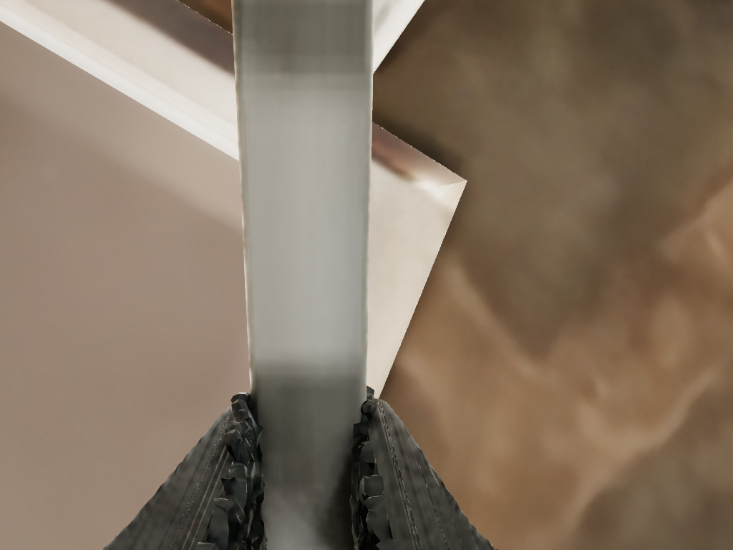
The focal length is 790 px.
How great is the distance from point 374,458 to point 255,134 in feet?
0.113

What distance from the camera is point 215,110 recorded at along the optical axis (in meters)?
0.334

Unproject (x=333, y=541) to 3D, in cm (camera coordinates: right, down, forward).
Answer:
(-0.4, 3.2, 9.6)

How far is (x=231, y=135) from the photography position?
1.105 feet

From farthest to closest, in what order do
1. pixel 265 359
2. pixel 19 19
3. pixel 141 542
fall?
pixel 19 19 > pixel 265 359 > pixel 141 542

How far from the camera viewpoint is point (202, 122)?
1.099ft

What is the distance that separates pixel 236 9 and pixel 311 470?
51 mm

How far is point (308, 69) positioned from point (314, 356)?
0.100ft

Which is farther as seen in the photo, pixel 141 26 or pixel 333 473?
pixel 141 26

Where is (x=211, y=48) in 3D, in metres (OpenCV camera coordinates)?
(-0.067, -0.099, 0.342)

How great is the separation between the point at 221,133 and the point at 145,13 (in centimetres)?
6.0

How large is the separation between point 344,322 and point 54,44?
29.2 centimetres

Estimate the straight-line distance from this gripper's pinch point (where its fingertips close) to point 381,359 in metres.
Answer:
0.230

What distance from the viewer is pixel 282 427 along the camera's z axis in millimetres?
89

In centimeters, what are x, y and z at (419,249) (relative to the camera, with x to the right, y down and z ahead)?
(2.4, -1.1, 35.4)

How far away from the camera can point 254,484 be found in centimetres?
8.5

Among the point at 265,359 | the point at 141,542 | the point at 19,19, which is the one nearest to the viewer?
the point at 141,542

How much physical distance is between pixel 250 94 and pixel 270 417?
0.118ft

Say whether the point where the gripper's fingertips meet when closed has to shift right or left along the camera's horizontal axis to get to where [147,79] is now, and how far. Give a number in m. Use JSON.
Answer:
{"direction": "left", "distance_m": 0.084}

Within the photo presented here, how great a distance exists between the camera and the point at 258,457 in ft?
0.294

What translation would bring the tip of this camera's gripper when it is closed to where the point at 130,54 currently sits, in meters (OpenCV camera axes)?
(-0.091, -0.112, 0.225)

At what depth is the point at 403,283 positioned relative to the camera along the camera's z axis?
0.345 meters

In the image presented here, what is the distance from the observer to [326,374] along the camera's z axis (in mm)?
86

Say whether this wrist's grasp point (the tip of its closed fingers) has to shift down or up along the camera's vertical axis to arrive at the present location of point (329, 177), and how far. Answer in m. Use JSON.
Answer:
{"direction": "up", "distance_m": 0.030}

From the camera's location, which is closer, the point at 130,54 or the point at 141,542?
the point at 141,542

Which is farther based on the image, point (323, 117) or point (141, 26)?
point (141, 26)

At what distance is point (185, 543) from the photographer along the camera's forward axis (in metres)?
0.063
